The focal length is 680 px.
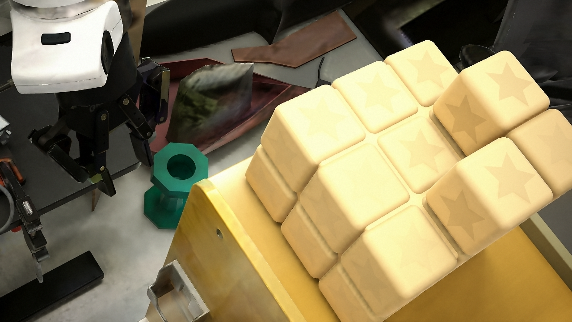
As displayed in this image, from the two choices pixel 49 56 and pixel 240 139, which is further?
pixel 240 139

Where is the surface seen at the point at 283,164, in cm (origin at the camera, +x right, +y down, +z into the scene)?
(-0.2, 0.3, 55.1)

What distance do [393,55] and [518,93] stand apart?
0.115 m

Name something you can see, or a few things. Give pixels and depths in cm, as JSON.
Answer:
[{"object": "flat brown cardboard", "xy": [317, 42], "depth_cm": 205.2}, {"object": "crumpled packaging", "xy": [201, 108], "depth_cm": 164.5}, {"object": "grey cable", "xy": [7, 226], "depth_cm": 81.8}]

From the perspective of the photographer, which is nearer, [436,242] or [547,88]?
[436,242]

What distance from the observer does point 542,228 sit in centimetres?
66.9

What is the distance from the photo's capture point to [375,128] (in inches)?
21.37

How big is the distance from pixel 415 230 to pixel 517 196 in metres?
0.078

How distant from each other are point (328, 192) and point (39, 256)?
54.7 cm

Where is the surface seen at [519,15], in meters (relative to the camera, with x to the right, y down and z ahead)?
(0.416, -0.258, 1.207)

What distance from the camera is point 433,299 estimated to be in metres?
0.621

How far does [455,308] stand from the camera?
62.3 cm

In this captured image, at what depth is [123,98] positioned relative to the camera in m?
0.596

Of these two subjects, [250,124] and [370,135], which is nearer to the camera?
[370,135]

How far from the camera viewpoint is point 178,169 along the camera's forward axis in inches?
61.69

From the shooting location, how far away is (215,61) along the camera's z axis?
5.910ft

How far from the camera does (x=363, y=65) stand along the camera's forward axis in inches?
81.44

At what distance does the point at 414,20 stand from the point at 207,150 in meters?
0.893
